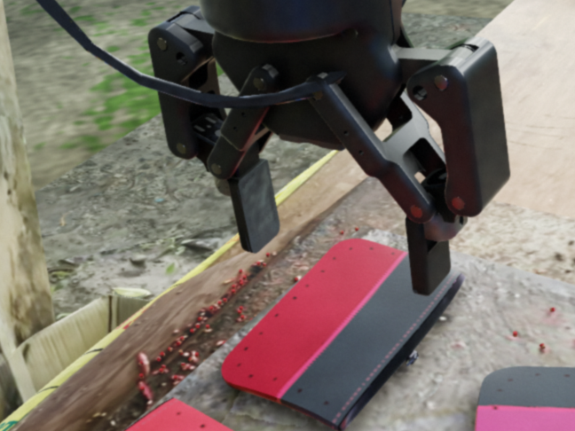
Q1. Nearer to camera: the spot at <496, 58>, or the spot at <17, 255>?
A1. I'd say the spot at <496, 58>.

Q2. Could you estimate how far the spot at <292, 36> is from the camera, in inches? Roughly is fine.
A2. Close to 14 inches.

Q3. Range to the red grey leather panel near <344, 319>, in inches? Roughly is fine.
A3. About 18 inches from the camera.

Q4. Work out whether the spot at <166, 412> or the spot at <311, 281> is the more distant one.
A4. I think the spot at <311, 281>.

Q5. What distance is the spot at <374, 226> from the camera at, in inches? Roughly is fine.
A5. The camera is 23 inches from the spot at <374, 226>.

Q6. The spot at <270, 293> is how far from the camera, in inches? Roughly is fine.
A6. Somewhere near 22 inches.

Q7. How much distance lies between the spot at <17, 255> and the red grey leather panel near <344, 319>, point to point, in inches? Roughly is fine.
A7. Straight line: 48 inches.

